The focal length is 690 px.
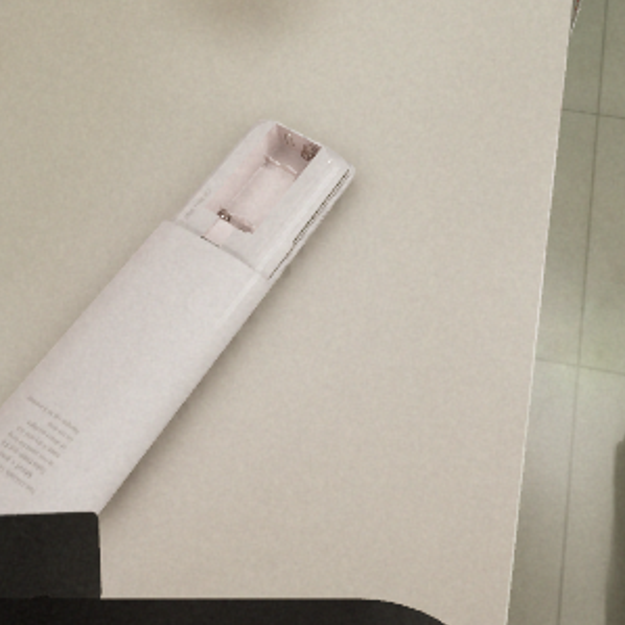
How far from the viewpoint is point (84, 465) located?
226mm

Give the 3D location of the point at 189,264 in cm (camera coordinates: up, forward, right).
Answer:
(1.7, 24.9, -4.2)

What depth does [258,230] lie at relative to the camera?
25.7cm

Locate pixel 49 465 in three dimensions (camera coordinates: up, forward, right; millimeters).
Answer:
(-47, 225, -80)

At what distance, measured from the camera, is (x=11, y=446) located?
229 mm

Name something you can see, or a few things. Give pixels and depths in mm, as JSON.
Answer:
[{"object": "white remote", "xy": [174, 320], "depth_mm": 241}]

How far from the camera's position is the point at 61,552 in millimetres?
96

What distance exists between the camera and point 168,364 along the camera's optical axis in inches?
9.35

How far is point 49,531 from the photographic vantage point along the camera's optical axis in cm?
9.3

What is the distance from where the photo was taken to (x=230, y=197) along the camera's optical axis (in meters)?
0.276

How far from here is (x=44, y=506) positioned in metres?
0.222
